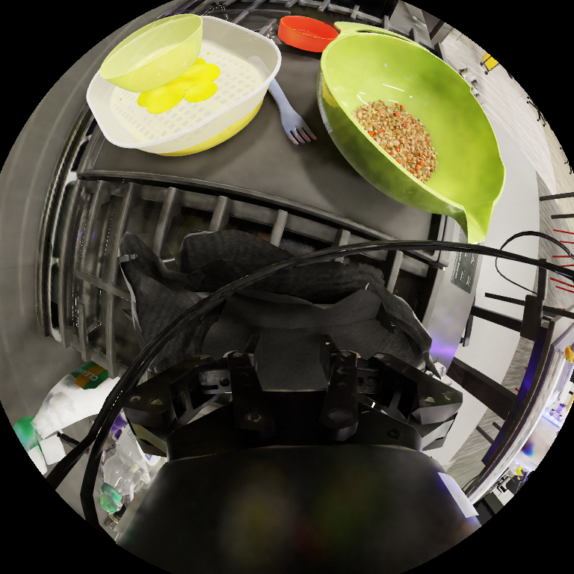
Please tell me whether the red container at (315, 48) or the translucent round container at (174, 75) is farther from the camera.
red container
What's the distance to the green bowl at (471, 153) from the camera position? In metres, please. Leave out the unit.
0.134
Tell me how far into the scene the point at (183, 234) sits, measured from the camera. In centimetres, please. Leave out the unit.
24.3
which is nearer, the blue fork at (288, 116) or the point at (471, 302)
blue fork at (288, 116)
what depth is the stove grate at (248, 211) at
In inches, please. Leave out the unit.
7.6
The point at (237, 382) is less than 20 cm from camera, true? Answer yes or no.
Yes
